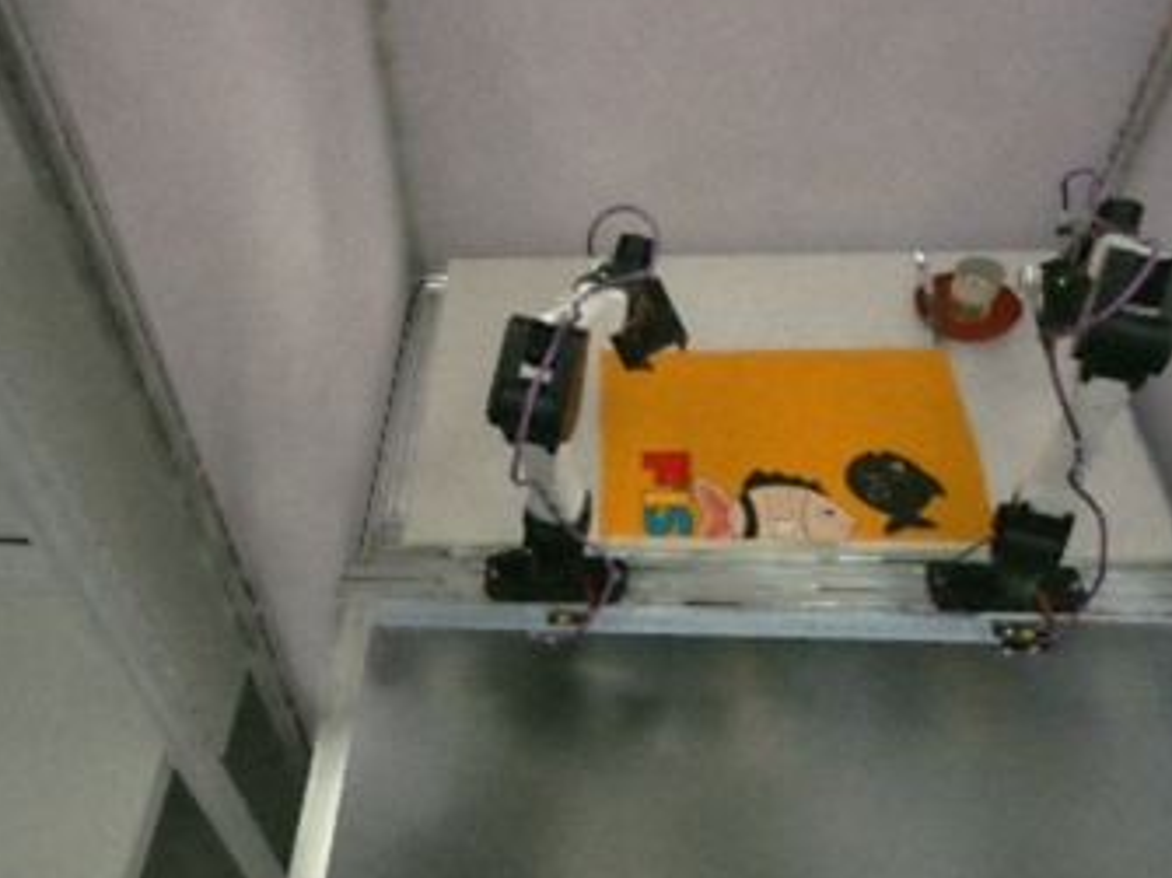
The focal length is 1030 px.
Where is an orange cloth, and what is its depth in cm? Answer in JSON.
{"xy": [827, 452], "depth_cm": 159.5}
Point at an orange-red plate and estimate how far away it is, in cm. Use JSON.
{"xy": [1005, 302], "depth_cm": 177.7}
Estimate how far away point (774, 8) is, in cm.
159.6
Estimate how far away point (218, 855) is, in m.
2.075
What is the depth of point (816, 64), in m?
1.656
